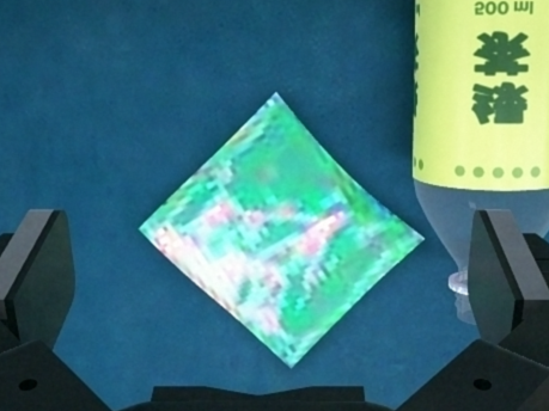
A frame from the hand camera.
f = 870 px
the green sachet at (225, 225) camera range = 411 millimeters
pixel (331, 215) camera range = 409 millimeters
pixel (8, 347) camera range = 136 millimeters
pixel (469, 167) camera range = 342 millimeters
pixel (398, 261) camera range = 412 millimeters
